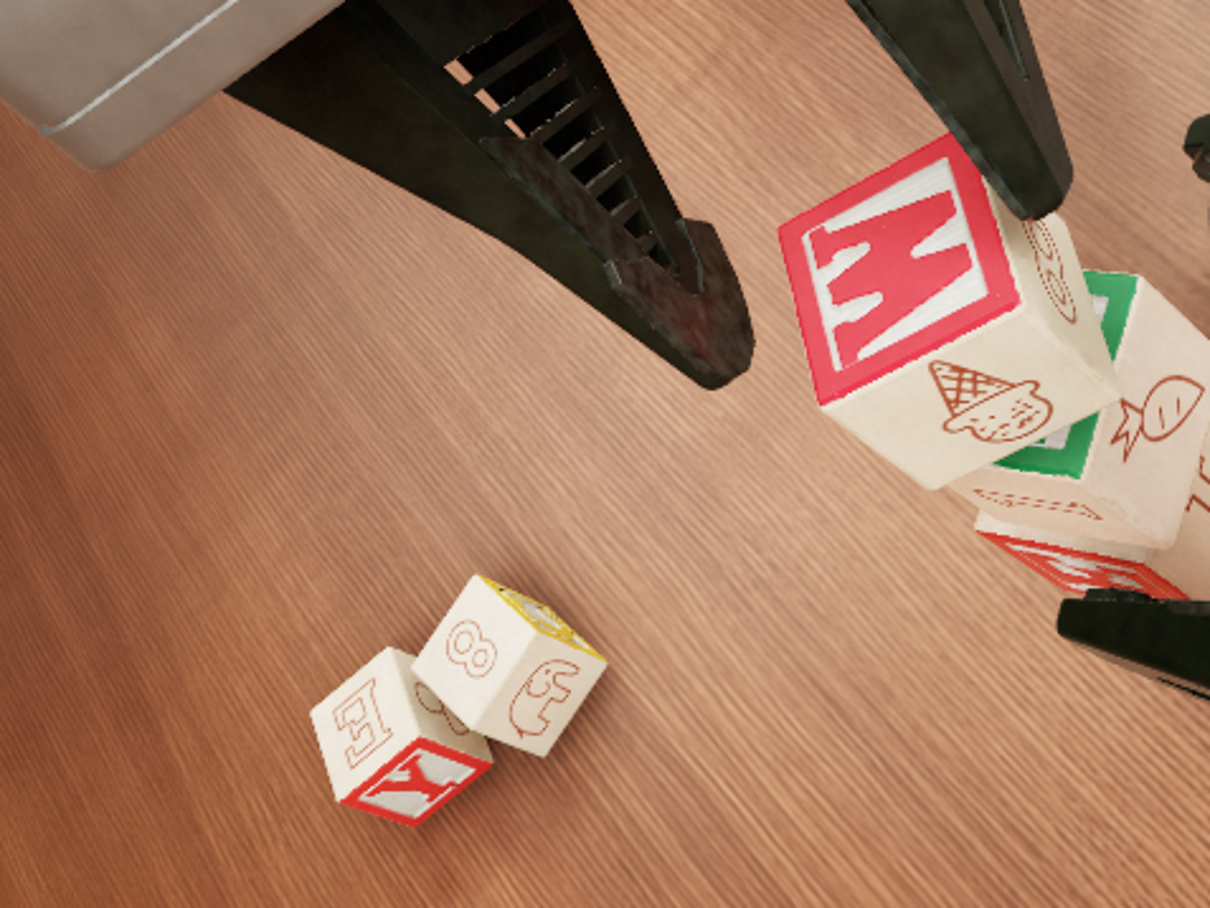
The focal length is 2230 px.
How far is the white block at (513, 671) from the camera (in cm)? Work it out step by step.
True size ≈ 4.1 cm
Endpoints: (441, 622), (573, 712)
Size in the image = √((573 - 441)² + (712 - 622)²) = 160 px
Depth = focal length · true size / size in the image = 2230 · 4.1 / 160 = 57.1 cm
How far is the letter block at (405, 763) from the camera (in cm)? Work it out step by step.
True size ≈ 4.2 cm
Endpoints: (340, 685), (442, 806)
Size in the image = √((442 - 340)² + (806 - 685)²) = 158 px
Depth = focal length · true size / size in the image = 2230 · 4.2 / 158 = 59.3 cm
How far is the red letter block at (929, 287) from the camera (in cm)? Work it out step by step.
True size ≈ 4.1 cm
Endpoints: (873, 172), (1009, 453)
Size in the image = √((1009 - 873)² + (453 - 172)²) = 312 px
Depth = focal length · true size / size in the image = 2230 · 4.1 / 312 = 29.3 cm
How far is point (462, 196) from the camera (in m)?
0.269
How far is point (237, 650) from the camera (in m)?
0.660
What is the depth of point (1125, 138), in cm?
54.9
